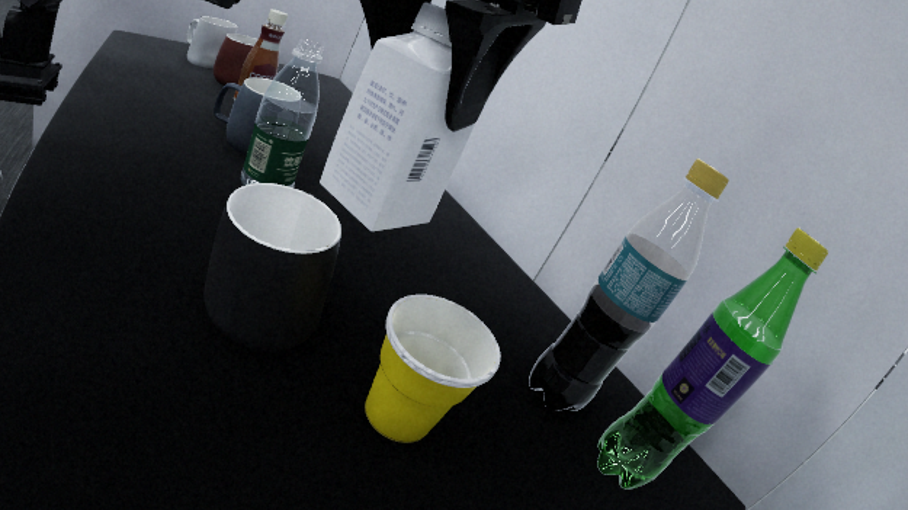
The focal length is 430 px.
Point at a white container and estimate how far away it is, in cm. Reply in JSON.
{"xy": [397, 128], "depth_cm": 21.8}
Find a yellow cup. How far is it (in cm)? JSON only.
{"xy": [452, 340], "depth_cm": 28.5}
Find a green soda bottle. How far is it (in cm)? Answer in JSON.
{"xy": [671, 416], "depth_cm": 25.9}
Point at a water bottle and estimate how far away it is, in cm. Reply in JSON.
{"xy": [266, 147], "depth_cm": 40.0}
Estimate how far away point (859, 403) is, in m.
0.243
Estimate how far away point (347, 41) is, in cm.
105.9
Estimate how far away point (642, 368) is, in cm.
43.3
